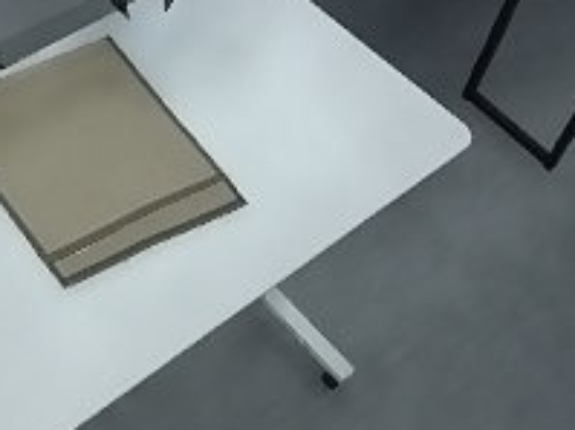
The surface at (275, 73) is how far from the camera?
Answer:
about 1.86 m
i need the depth for the beige towel located at (88, 131)
Answer:
about 1.70 m
How far away does the surface at (544, 341) sit from the point where this was shot?
Answer:
about 2.60 m
The surface at (518, 139) is how far from the camera?
Answer:
about 2.98 m
Depth to the surface at (247, 125), please.
Answer:
about 1.77 m
